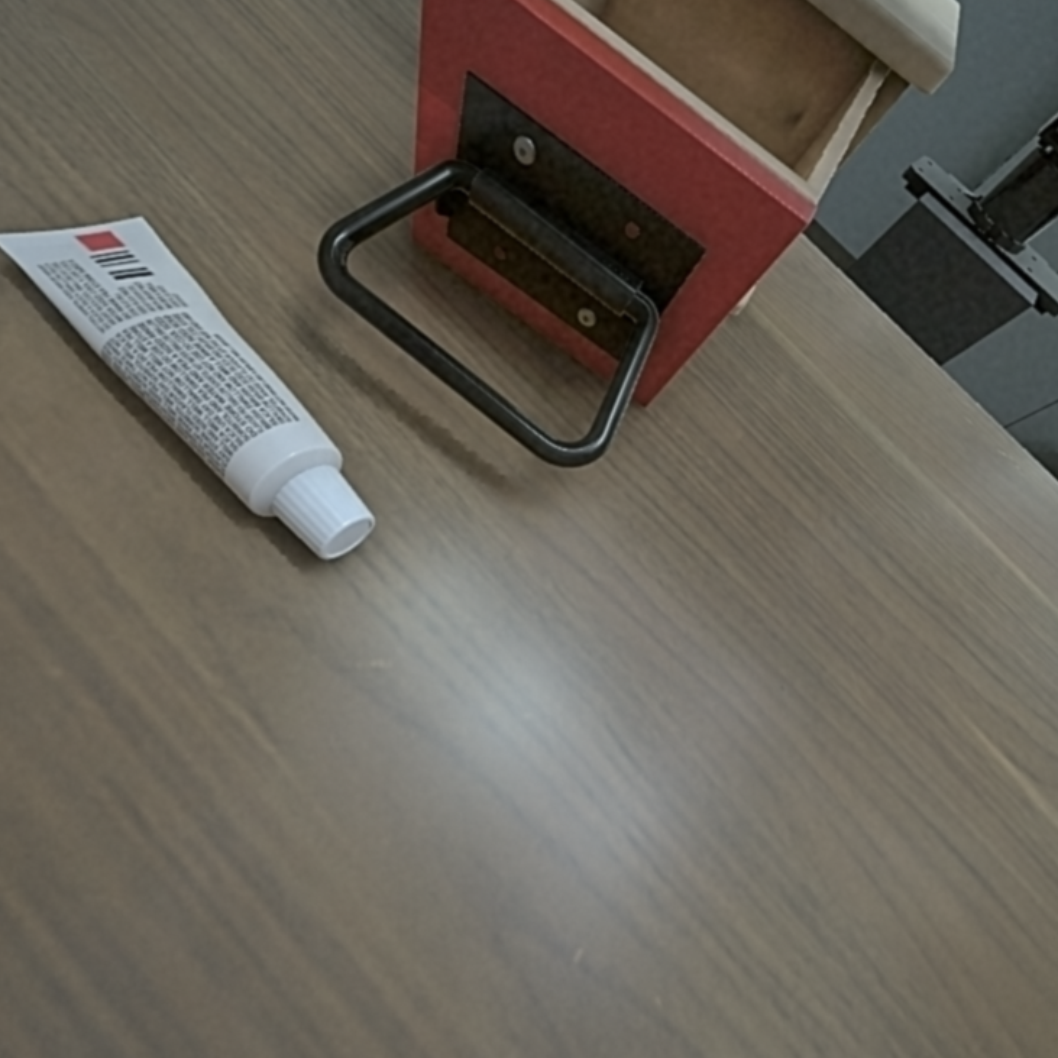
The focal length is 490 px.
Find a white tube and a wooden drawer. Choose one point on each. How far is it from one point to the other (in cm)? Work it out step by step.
White tube: pixel (129, 267), depth ≈ 13.4 cm
Wooden drawer: pixel (556, 61), depth ≈ 12.2 cm
Offset across the image ≈ 12.5 cm
Depth offset = 13.4 - 12.2 = 1.2 cm
Total distance = √(offset across the image² + depth offset²) = √(12.5² + 1.2²) = 12.6 cm
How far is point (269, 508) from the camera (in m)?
0.120
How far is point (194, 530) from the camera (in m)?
0.123
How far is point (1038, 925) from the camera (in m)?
0.163
